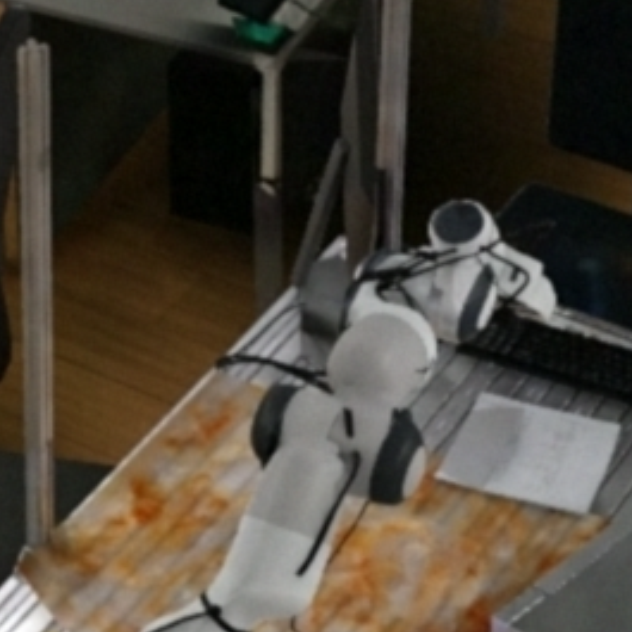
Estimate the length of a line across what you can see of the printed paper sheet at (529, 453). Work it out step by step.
Physical size ≈ 22.1 cm
Edge pixels: (458, 436), (605, 471)
Apparent size = √((605 − 458)² + (471 − 436)²) = 151 px
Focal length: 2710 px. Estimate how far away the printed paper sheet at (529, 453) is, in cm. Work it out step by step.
Depth = focal length × physical size / apparent size = 2710 × 22.1 / 151 = 396.6 cm
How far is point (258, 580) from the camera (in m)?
3.166
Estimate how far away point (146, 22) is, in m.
5.040
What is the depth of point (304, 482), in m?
3.179
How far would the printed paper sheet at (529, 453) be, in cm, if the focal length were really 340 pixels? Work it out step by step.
Depth = focal length × physical size / apparent size = 340 × 22.1 / 151 = 49.8 cm
